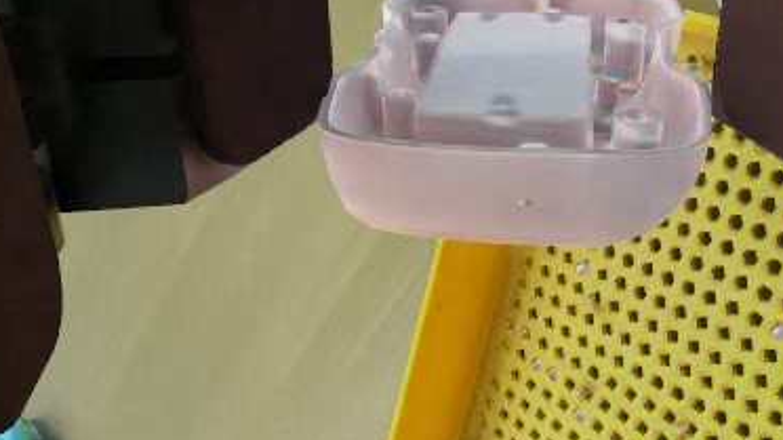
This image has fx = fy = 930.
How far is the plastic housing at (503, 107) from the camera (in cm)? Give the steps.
True size ≈ 5.5 cm
Edges: (322, 100), (711, 115)
Apparent size = √((711 - 322)² + (115 - 100)²) = 389 px
Depth = focal length · true size / apparent size = 930 · 5.5 / 389 = 13.1 cm
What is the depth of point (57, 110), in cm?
10.1
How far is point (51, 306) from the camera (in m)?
0.08
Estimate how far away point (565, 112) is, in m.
0.14
